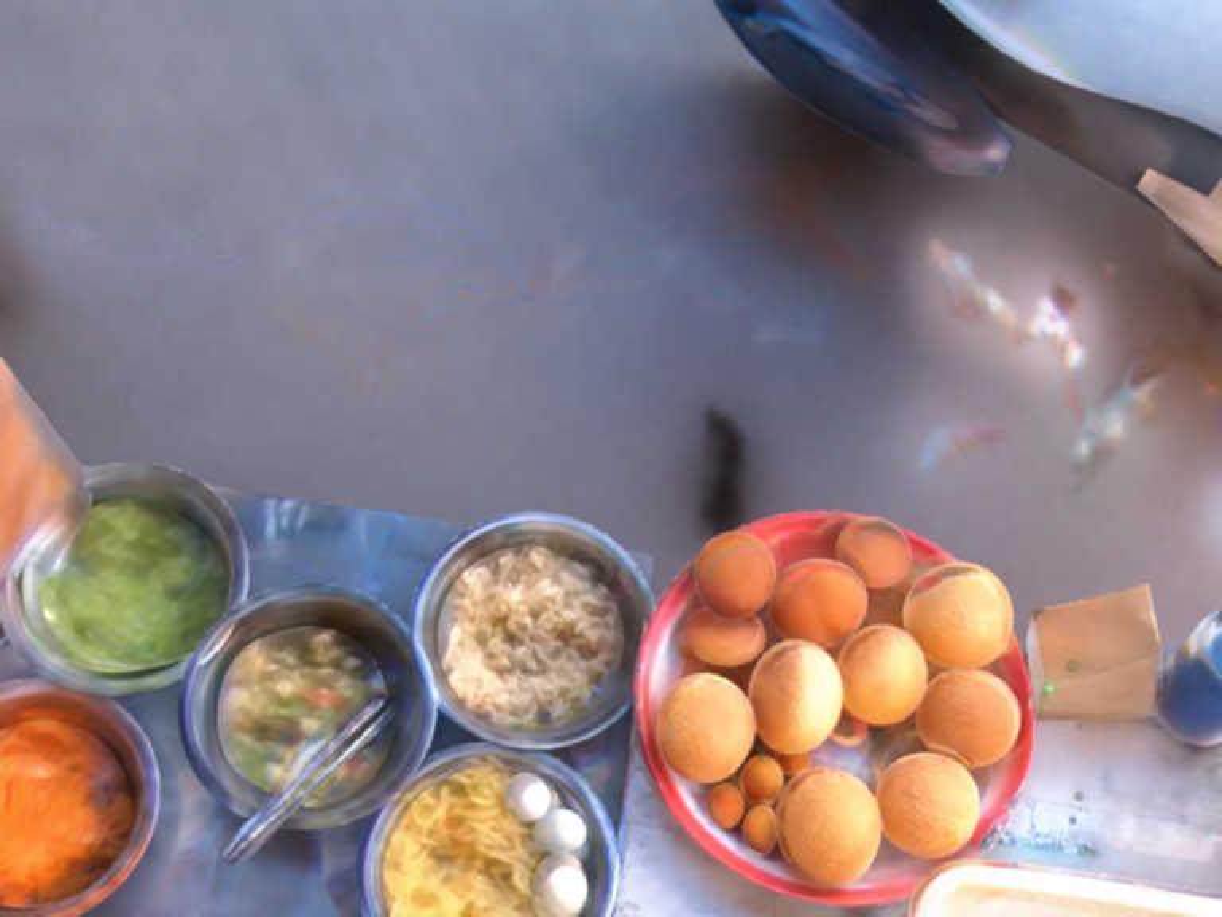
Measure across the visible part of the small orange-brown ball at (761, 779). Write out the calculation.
Physical size ~ 4.5 cm
Edges: (761, 754), (761, 805)
Size in pixels = 805 - 754 = 51 px
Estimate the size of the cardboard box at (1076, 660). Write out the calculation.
Physical size ~ 12.2 cm
Edges: (1029, 667), (1161, 648)
Size in pixels = sqrt((1161 - 1029)**2 + (667 - 648)**2) = 133 px
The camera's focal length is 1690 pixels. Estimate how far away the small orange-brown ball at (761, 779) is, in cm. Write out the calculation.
Depth = focal length * physical size / size in pixels = 1690 * 4.5 / 51 = 149.1 cm
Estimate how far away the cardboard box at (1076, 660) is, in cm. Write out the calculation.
Depth = focal length * physical size / size in pixels = 1690 * 12.2 / 133 = 155.0 cm
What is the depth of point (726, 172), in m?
2.782
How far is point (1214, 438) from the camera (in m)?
2.656
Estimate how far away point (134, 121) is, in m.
2.725
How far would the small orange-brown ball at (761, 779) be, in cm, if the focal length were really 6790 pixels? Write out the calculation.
Depth = focal length * physical size / size in pixels = 6790 * 4.5 / 51 = 599.1 cm
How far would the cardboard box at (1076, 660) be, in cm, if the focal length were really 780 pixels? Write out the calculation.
Depth = focal length * physical size / size in pixels = 780 * 12.2 / 133 = 71.5 cm
